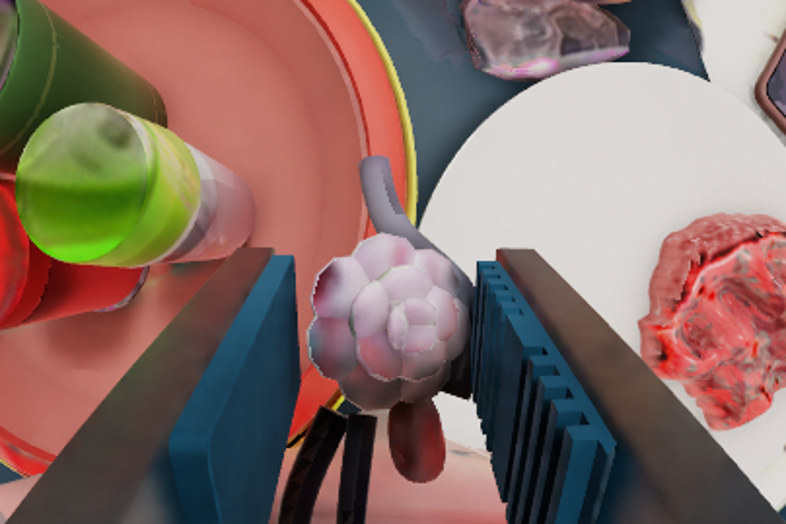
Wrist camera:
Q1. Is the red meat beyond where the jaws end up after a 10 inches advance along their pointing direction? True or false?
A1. false

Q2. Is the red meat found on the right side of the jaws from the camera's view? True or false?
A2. true

